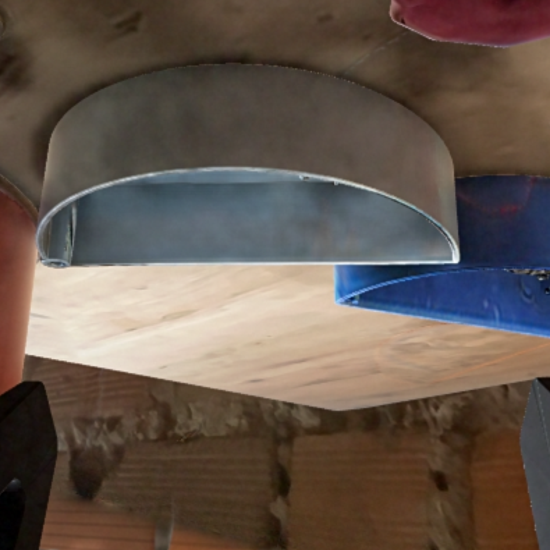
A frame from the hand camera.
Nearer to camera: the point at (449, 135), or the point at (456, 542)?
It's the point at (449, 135).
What's the z-distance of the point at (443, 224) from the camera?
The point at (443, 224) sits about 155 mm away.
The point at (251, 311) is further than the pale grey half round tray seen at (198, 160) by how much?
Close to 161 mm.
camera to the point at (67, 135) distance pls
It's roughly 157 mm from the lens.
Check the photo: how much farther is the point at (123, 224) than the point at (506, 63)?
43 mm.
